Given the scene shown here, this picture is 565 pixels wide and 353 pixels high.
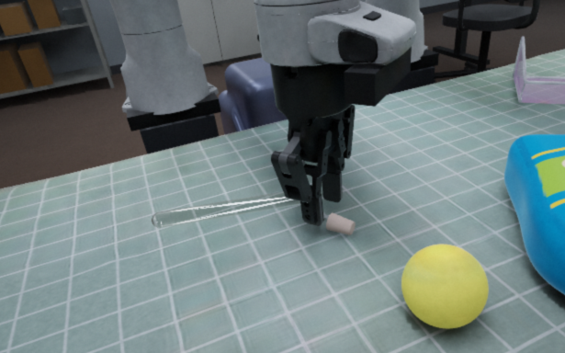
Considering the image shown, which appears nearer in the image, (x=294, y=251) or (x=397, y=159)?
(x=294, y=251)

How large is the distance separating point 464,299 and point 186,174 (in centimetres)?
43.1

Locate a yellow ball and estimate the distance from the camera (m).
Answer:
(426, 278), 0.304 m

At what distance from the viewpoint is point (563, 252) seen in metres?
0.313

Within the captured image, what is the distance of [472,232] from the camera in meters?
0.428

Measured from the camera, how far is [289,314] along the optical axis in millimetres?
363

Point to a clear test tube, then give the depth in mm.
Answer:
[275, 198], 498 mm

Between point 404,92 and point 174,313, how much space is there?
61.4 centimetres

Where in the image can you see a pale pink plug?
(343,224)

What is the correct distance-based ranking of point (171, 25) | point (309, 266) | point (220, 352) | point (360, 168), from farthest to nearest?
1. point (171, 25)
2. point (360, 168)
3. point (309, 266)
4. point (220, 352)

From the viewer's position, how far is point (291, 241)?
17.76 inches

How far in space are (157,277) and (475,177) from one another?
396 millimetres

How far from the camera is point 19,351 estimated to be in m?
0.366

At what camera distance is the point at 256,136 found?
70.2cm

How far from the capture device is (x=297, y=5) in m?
0.317

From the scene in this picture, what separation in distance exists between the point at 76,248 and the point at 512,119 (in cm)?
64.9

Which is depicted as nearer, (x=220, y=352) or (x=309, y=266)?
(x=220, y=352)

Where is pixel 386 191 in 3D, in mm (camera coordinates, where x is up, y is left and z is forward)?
(-19, -130, 513)

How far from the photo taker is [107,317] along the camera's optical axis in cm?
38.7

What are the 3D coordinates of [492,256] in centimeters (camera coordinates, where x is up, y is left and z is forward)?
(-7.8, -20.5, 39.3)
